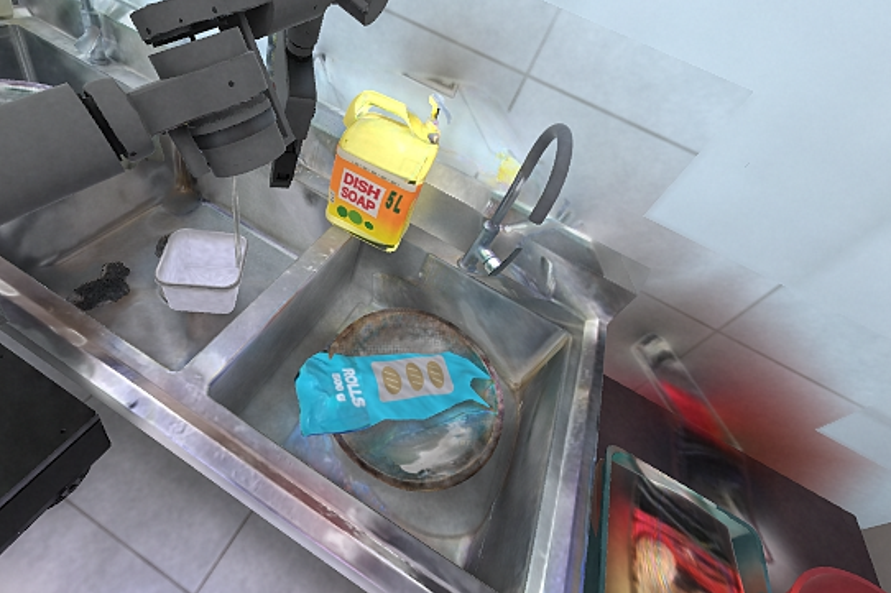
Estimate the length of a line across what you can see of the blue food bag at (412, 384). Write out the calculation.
True span ≈ 41.7 cm
Opposite edges: (297, 394), (491, 378)
Span in pixels = √((491 − 297)² + (394 − 378)²) = 195 px
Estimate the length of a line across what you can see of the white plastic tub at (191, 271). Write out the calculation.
True span ≈ 17.9 cm
Opposite edges: (156, 266), (243, 275)
Span in pixels = √((243 − 156)² + (275 − 266)²) = 87 px
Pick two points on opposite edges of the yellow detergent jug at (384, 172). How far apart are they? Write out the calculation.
True span ≈ 18.3 cm
Opposite edges: (335, 158), (423, 183)
Span in pixels = √((423 − 335)² + (183 − 158)²) = 91 px
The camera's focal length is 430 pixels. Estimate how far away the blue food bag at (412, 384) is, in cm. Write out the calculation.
Depth = focal length × true span ÷ span in pixels = 430 × 41.7 ÷ 195 = 92.0 cm
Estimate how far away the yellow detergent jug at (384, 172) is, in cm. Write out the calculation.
Depth = focal length × true span ÷ span in pixels = 430 × 18.3 ÷ 91 = 86.5 cm
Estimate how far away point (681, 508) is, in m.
0.766
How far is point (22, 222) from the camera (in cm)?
86.5
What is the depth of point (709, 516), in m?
0.776
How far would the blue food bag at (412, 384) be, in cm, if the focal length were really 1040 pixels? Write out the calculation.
Depth = focal length × true span ÷ span in pixels = 1040 × 41.7 ÷ 195 = 222.4 cm
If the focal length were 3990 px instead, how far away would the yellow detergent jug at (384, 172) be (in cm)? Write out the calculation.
Depth = focal length × true span ÷ span in pixels = 3990 × 18.3 ÷ 91 = 802.4 cm
